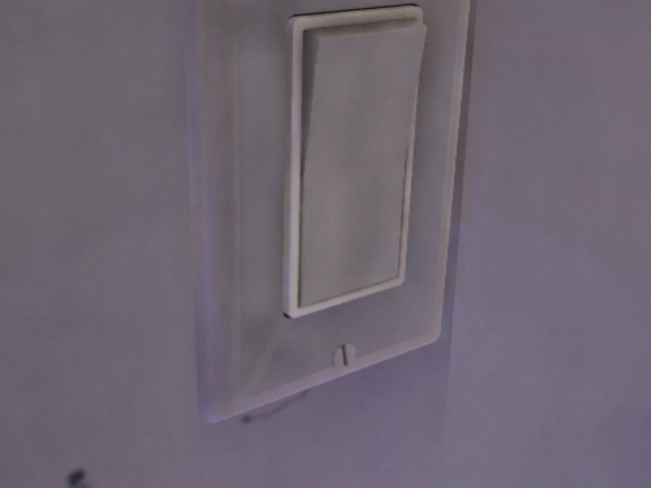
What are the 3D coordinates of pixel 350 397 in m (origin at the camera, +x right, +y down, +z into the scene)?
(0.006, 0.039, 0.232)

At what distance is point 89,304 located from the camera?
17.7 cm

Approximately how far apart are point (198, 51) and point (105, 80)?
0.059 ft

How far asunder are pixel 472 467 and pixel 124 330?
0.384 feet

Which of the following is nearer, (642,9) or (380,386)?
(642,9)

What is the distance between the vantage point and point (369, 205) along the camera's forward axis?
0.200 meters

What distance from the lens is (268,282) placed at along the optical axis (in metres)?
0.193

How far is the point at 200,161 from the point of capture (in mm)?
177

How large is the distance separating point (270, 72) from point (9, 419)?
84 mm

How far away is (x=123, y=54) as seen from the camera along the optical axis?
165 mm

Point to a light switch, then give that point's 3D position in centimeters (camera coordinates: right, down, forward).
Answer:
(384, 71), at (1.2, -3.6, 18.6)

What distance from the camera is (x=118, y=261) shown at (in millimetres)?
178

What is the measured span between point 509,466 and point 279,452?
6.4cm

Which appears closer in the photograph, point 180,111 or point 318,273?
point 180,111

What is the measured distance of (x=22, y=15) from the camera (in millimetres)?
151

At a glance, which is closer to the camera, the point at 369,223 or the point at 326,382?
the point at 369,223

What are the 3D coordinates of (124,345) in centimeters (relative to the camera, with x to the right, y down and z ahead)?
(-4.1, 2.1, 18.5)

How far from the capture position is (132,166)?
0.173 m
